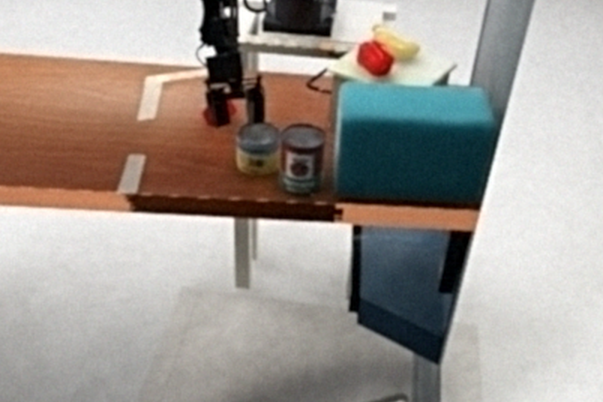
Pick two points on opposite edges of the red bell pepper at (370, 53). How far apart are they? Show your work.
Actual size ≈ 6.4 cm
Endpoints: (360, 43), (389, 72)
Size in pixels = √((389 - 360)² + (72 - 43)²) = 41 px
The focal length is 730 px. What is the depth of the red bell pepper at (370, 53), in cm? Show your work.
Distance = focal length · actual size / size in pixels = 730 · 6.4 / 41 = 114.0 cm
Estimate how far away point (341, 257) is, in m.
2.112
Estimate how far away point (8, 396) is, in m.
1.694
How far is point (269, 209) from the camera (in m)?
1.099
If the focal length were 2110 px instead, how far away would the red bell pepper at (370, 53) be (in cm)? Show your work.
Distance = focal length · actual size / size in pixels = 2110 · 6.4 / 41 = 329.4 cm
